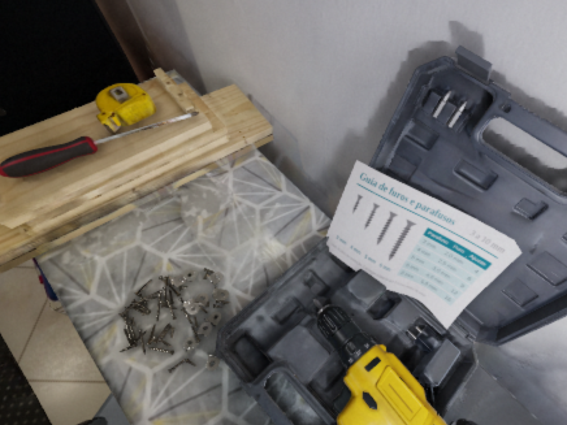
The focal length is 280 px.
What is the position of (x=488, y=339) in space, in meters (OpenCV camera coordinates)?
(0.249, 0.155, 0.285)

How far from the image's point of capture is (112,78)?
2.339ft

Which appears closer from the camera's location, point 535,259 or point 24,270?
point 535,259

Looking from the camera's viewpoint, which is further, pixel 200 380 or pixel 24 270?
pixel 24 270

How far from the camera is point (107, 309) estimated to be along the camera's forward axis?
0.41 meters

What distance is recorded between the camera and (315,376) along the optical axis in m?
0.32

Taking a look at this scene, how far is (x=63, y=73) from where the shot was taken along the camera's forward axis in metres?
0.66

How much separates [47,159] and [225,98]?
0.949ft

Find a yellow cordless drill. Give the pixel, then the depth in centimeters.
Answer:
(398,406), 24.0 centimeters

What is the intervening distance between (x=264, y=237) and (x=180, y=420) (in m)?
0.26

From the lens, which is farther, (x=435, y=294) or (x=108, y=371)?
(x=108, y=371)

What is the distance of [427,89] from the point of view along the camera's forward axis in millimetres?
273

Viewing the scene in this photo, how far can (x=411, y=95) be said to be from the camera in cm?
27.1

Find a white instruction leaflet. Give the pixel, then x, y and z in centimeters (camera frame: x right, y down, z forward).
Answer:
[384,238], at (13.3, 3.5, 34.2)

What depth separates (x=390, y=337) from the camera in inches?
13.02

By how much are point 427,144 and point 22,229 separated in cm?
54.7

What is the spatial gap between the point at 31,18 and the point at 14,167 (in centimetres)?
33.6

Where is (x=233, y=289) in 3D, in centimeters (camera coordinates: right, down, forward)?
(-6.6, 11.3, 40.3)

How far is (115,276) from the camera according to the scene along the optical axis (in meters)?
0.43
